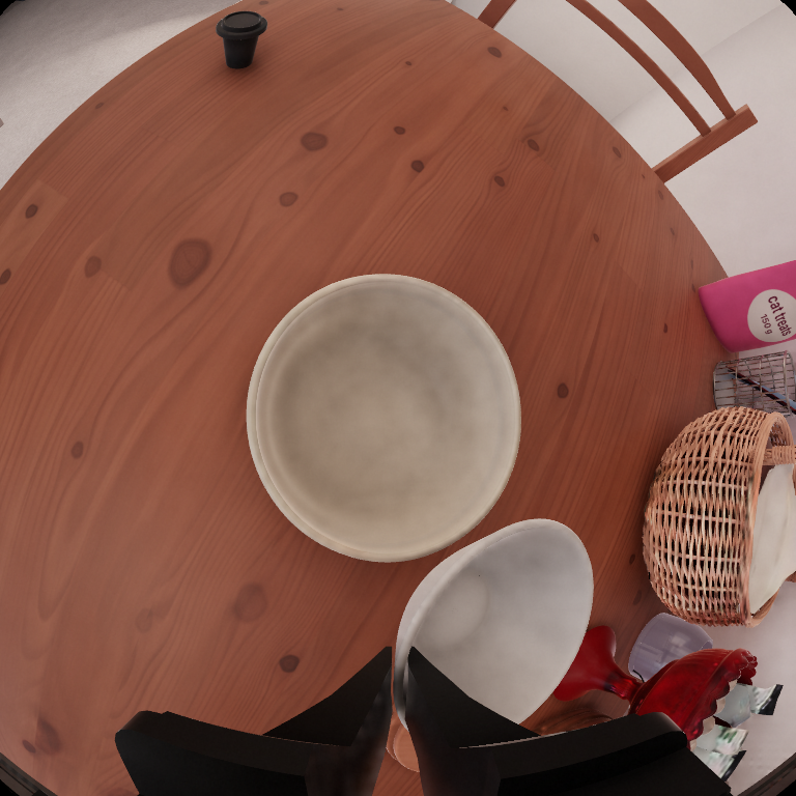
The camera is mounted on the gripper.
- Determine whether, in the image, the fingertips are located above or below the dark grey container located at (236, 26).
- Below
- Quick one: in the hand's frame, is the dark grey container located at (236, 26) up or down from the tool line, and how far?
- Up: 337mm
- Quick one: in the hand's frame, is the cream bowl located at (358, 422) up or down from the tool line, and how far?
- Up: 80mm
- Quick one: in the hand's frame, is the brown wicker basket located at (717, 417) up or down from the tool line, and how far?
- Up: 82mm
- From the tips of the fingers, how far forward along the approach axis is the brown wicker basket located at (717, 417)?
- Approximately 138mm
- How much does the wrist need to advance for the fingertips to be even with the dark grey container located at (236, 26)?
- Approximately 17mm
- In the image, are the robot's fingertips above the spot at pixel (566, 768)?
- Yes
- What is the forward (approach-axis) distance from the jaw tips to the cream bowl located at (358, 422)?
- Approximately 94mm
